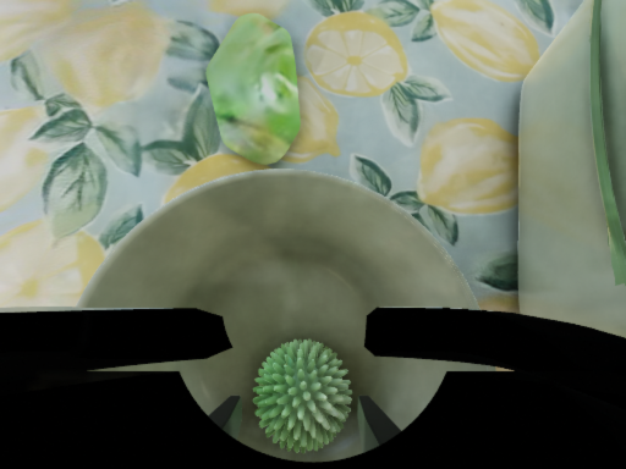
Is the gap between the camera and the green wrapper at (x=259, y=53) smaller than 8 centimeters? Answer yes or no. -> no
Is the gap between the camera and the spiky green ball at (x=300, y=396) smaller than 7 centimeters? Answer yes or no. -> no
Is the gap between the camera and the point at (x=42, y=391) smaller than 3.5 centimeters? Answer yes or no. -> yes
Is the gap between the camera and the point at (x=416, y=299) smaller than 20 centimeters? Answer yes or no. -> yes
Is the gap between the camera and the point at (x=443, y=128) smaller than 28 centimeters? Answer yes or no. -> yes
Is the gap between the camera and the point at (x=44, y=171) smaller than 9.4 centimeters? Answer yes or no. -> no
